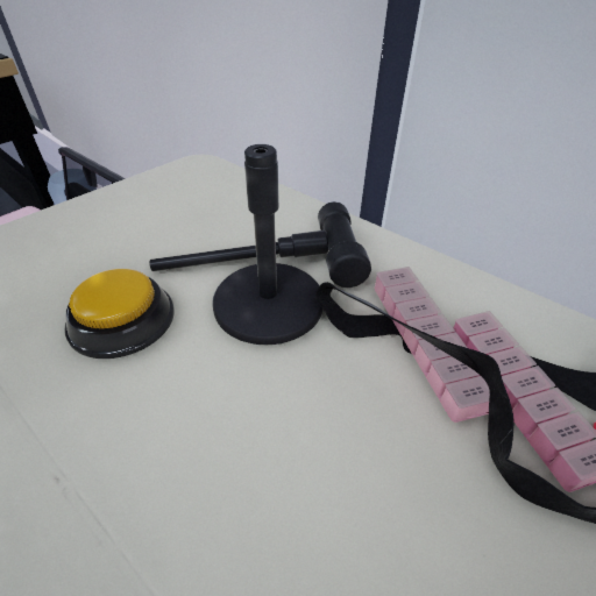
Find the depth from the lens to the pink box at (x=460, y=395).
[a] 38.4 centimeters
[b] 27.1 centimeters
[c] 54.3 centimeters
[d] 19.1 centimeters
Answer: [b]
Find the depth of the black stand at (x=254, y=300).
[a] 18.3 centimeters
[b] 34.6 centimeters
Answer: [b]
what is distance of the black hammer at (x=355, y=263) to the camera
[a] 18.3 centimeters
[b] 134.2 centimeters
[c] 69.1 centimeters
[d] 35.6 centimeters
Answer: [d]
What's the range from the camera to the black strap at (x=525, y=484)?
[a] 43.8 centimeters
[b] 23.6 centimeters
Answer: [b]
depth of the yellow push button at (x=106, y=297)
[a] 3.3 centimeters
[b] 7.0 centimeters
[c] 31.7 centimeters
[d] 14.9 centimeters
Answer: [c]
